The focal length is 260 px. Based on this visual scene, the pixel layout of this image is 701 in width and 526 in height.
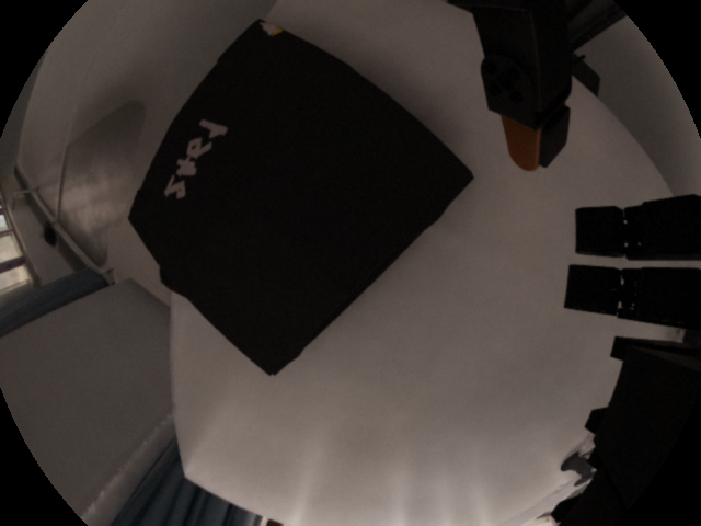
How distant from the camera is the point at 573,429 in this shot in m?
0.290

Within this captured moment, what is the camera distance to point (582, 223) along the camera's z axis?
9.2 centimetres

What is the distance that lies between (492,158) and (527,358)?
0.833 ft

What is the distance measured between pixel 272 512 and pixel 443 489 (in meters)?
0.509

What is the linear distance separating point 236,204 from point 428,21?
28.8cm

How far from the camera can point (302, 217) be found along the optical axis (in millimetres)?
200

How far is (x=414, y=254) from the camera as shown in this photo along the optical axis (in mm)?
253

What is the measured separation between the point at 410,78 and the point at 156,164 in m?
0.299

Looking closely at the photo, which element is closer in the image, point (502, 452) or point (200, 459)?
point (502, 452)

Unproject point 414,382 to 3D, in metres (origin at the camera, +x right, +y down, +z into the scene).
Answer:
(0.080, 0.150, 0.290)

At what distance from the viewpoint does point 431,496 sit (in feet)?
1.193

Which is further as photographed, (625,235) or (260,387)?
(260,387)

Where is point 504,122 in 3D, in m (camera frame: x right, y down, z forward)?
(0.059, -0.054, 0.076)

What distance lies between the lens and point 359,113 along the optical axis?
7.36 inches

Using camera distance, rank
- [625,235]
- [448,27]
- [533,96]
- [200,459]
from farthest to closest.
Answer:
[200,459]
[448,27]
[625,235]
[533,96]

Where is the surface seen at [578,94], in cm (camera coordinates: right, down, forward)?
(28.5, -21.0, 17.7)

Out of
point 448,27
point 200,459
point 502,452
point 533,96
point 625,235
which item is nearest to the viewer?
point 533,96

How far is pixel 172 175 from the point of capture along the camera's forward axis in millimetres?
220

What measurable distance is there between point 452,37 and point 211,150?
28.3 cm

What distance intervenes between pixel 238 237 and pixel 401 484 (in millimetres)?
511

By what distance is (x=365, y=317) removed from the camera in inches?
10.84

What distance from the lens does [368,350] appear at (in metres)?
0.285

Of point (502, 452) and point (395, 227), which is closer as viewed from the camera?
point (395, 227)
